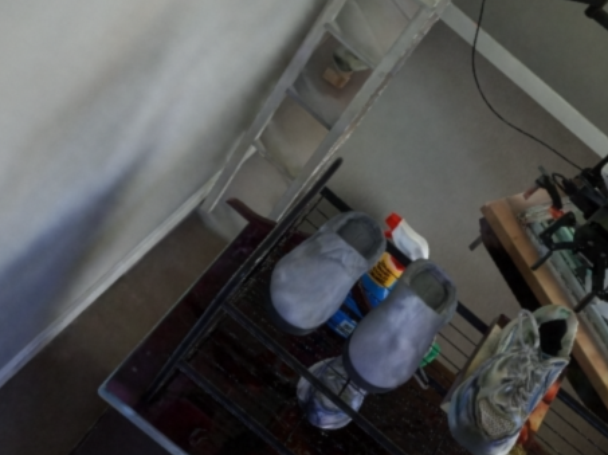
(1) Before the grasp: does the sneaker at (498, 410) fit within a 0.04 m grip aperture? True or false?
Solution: false
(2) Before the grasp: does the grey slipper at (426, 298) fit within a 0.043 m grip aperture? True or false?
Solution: false
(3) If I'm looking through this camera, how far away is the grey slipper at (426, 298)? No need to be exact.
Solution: 1.3 m
